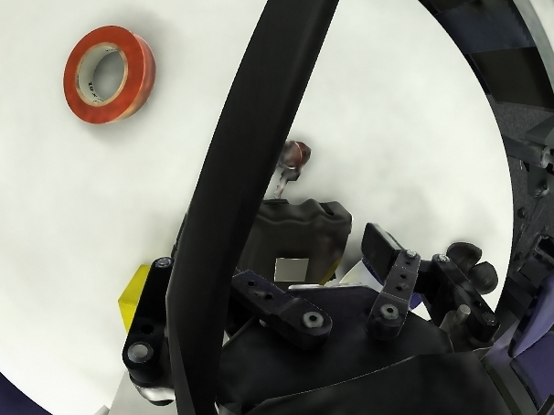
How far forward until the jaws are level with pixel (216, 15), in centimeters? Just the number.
2
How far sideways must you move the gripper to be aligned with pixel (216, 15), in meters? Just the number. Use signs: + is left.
+0.05
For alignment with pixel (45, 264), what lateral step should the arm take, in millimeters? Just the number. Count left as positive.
+251
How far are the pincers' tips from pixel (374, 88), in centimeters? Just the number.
11
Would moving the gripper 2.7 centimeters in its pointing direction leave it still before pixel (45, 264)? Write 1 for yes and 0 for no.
0
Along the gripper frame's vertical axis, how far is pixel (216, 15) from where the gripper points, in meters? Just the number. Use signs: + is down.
-0.14
